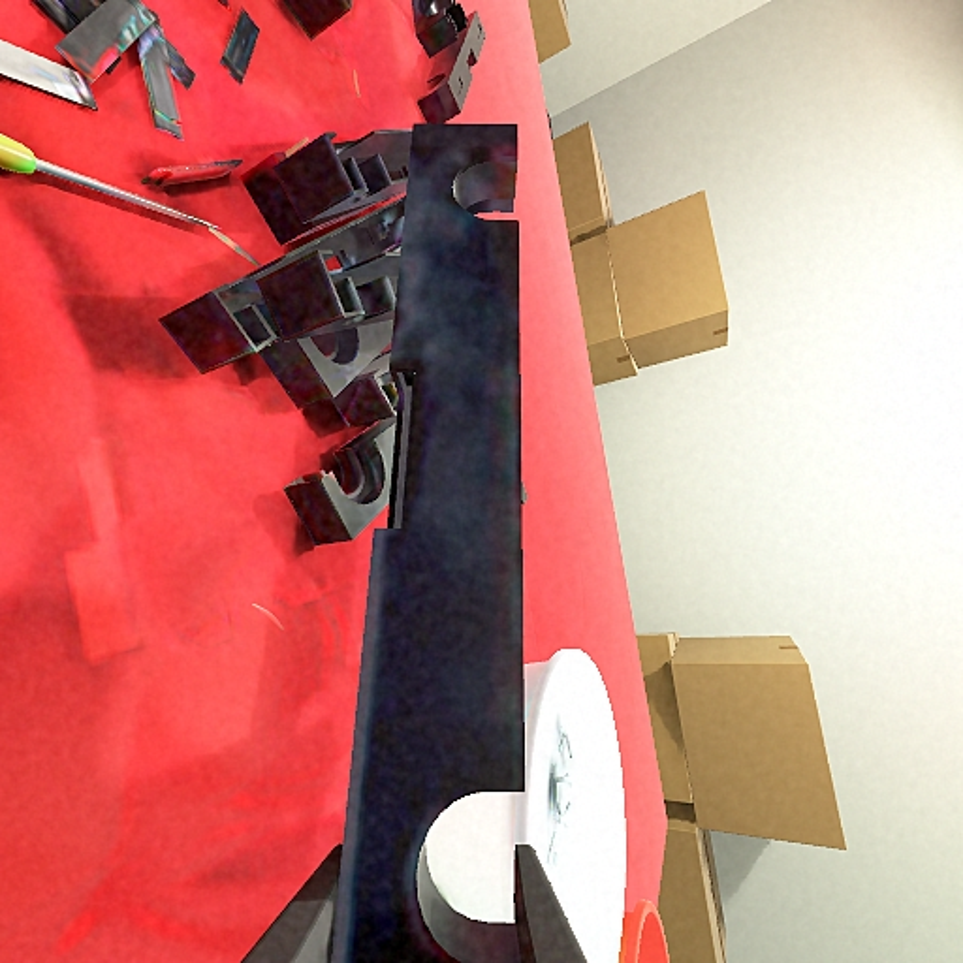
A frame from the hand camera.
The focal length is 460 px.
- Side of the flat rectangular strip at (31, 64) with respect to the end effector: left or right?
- Left
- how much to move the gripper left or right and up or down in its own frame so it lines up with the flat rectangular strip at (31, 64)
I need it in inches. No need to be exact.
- Left 5 in, up 7 in
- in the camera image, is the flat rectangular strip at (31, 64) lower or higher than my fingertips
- Higher
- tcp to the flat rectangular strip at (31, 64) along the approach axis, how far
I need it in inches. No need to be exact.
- 3 in
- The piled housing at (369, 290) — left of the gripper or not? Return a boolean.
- True
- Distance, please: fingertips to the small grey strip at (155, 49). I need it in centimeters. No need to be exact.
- 26 cm
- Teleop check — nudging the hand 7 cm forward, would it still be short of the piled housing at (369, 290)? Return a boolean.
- True
